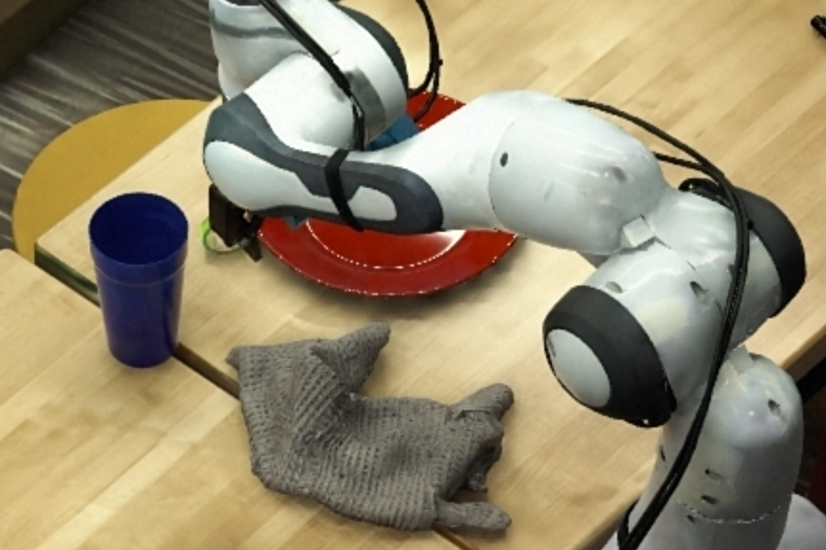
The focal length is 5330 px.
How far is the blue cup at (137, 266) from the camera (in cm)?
493.6
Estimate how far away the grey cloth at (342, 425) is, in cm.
464.8
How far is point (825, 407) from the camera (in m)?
5.093
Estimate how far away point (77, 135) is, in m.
5.373
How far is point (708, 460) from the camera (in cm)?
401.5
